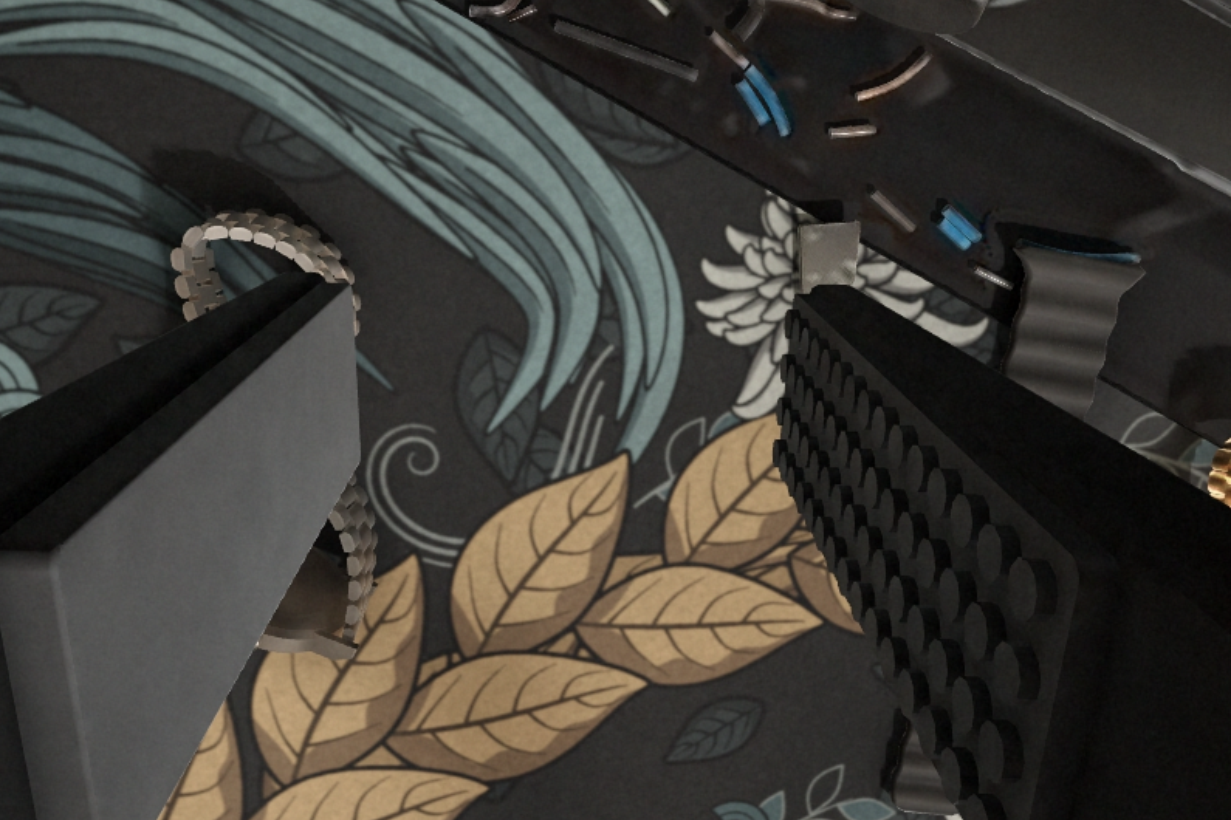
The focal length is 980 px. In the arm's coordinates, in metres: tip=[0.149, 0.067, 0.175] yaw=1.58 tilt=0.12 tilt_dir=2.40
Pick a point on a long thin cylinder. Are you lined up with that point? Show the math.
Long thin cylinder: at (598, 41)
Where the gripper would land: (532, 285)
Error right in the image: about 0.011 m
Error up in the image: about 0.047 m
Image right, in the arm's axes = (cos(yaw), sin(yaw)) = (cos(1.58), sin(1.58)) = (-0.009, 1.000)
Image up, in the arm's axes = (-sin(yaw), cos(yaw)) = (-1.000, -0.009)
Move = error right * image right + error up * image up = 0.011 * (-0.009, 1.000) + 0.047 * (-1.000, -0.009) = (-0.047, 0.011) m
Goal = tip + move = (0.149, 0.067) + (-0.047, 0.011) = (0.102, 0.078) m
Length of the move = sqrt((-0.047)^2 + 0.011^2) = 0.048 m
Lined up (within 0.02 m)? 0.048 >= 0.02, so no
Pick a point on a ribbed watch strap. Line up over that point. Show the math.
Ribbed watch strap: at (1045, 325)
Where the gripper would land: (532, 285)
Error right in the image: about 0.107 m
Error up in the image: about -0.007 m
Image right, in the arm's axes = (cos(yaw), sin(yaw)) = (cos(1.58), sin(1.58)) = (-0.009, 1.000)
Image up, in the arm's axes = (-sin(yaw), cos(yaw)) = (-1.000, -0.009)
Move = error right * image right + error up * image up = 0.107 * (-0.009, 1.000) + (-0.007) * (-1.000, -0.009) = (0.006, 0.107) m
Goal = tip + move = (0.149, 0.067) + (0.006, 0.107) = (0.155, 0.174) m
Length of the move = sqrt(0.006^2 + 0.107^2) = 0.107 m
Lined up already (within 0.02 m)? 0.107 >= 0.02, so no
